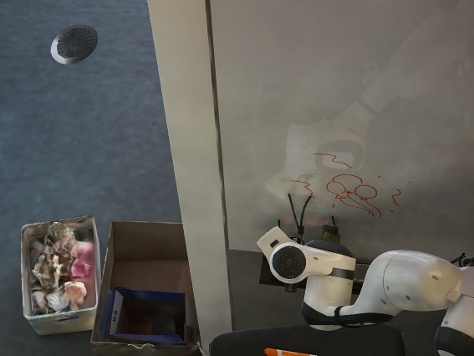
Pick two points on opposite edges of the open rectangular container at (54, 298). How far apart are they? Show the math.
Real size ~ 40.5 cm
Edges: (58, 219), (64, 333)
Size in the image = sqrt((64 - 58)**2 + (333 - 219)**2) = 114 px
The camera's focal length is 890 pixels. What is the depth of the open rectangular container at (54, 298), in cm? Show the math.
Depth = focal length * real size / size in the image = 890 * 40.5 / 114 = 316.2 cm
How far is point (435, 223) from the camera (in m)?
1.95
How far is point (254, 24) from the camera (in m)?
1.52
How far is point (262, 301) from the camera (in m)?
2.44
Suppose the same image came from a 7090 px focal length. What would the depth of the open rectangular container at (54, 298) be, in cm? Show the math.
Depth = focal length * real size / size in the image = 7090 * 40.5 / 114 = 2518.8 cm
